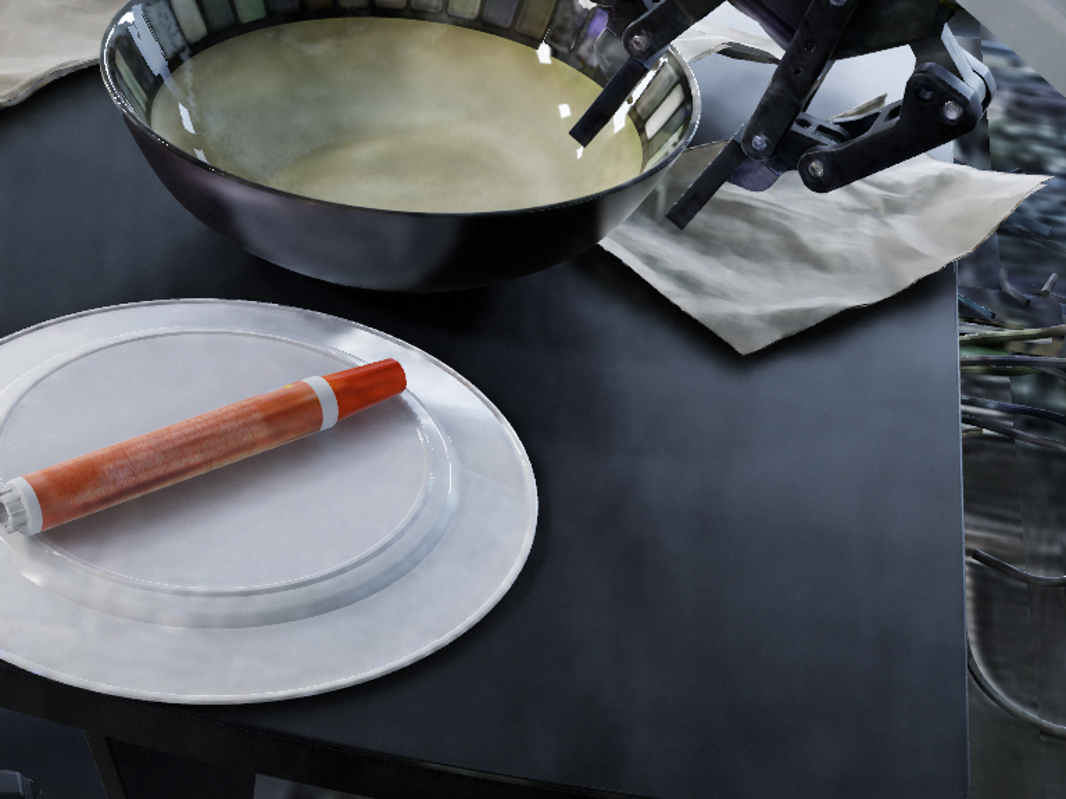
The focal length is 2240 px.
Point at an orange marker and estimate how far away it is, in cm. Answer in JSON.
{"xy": [68, 495], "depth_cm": 60.4}
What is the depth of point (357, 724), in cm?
58.1
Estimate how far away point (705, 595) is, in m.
0.64
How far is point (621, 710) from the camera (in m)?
0.60
